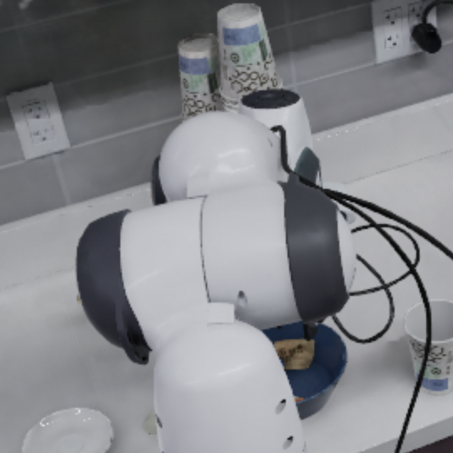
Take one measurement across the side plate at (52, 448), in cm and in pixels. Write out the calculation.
True size ~ 12.1 cm
Edge pixels: (23, 441), (111, 441)
Size in the image = 111 - 23 = 88 px
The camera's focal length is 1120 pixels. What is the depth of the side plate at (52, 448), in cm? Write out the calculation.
Distance from the camera = focal length * true size / size in the image = 1120 * 12.1 / 88 = 154.0 cm
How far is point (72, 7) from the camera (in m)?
1.623
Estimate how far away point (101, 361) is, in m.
1.667
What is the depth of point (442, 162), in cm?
201.3
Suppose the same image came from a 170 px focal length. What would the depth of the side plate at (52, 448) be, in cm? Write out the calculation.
Distance from the camera = focal length * true size / size in the image = 170 * 12.1 / 88 = 23.4 cm
